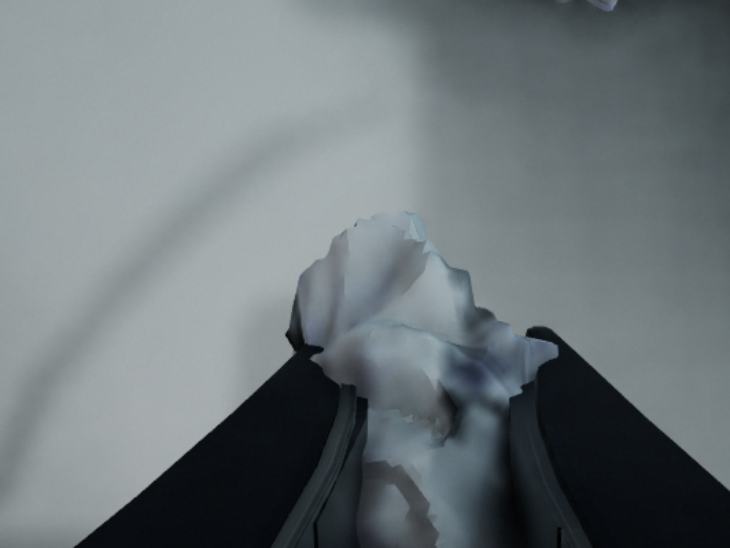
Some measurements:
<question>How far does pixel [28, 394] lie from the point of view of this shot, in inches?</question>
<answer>About 8.6 inches</answer>
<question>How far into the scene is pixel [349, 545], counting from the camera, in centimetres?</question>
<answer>About 10.1 centimetres</answer>
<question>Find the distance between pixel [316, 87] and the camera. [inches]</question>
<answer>About 8.6 inches</answer>
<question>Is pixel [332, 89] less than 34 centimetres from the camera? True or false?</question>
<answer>True</answer>
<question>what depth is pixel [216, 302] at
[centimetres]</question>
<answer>About 21.8 centimetres</answer>
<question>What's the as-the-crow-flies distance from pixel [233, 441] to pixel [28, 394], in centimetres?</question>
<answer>About 12.5 centimetres</answer>
